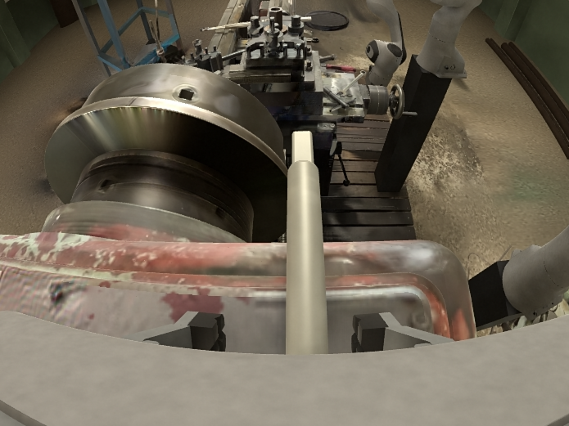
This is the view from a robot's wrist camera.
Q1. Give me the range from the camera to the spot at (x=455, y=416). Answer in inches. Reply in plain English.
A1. The spot at (x=455, y=416) sits about 1.4 inches away.

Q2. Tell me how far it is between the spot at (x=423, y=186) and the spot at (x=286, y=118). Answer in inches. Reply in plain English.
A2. My estimate is 50.3 inches.

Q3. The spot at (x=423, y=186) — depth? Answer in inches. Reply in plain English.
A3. I'd estimate 69.8 inches.

